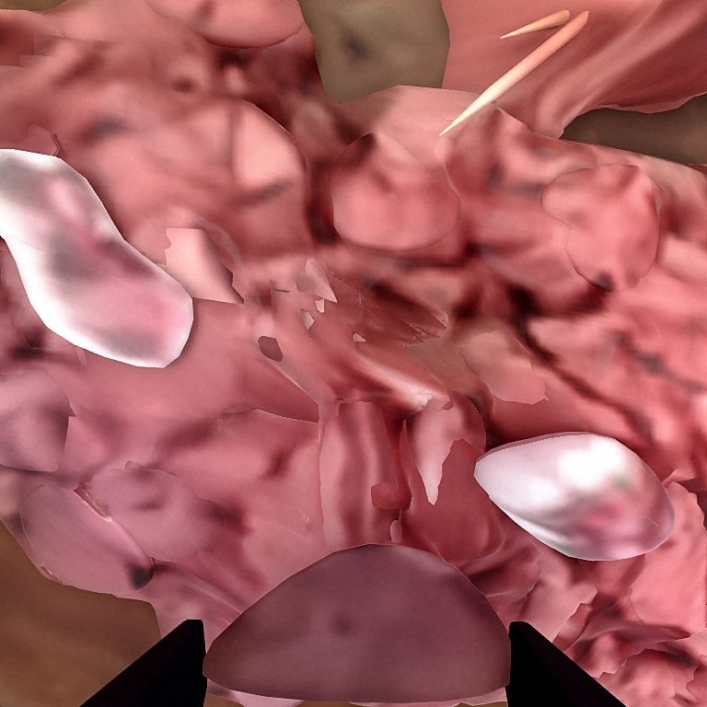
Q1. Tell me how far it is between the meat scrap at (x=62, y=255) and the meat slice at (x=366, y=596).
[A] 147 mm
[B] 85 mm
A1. [B] 85 mm

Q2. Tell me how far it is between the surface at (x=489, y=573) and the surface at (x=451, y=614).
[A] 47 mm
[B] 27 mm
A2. [A] 47 mm

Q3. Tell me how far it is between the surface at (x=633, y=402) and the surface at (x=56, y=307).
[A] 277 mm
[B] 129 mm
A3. [B] 129 mm

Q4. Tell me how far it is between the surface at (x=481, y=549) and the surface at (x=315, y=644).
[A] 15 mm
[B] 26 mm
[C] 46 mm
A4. [C] 46 mm

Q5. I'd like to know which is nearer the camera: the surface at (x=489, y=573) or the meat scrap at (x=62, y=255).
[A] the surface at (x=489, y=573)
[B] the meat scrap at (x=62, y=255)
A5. [B] the meat scrap at (x=62, y=255)

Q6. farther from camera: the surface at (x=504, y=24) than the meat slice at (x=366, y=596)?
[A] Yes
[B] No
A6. [A] Yes

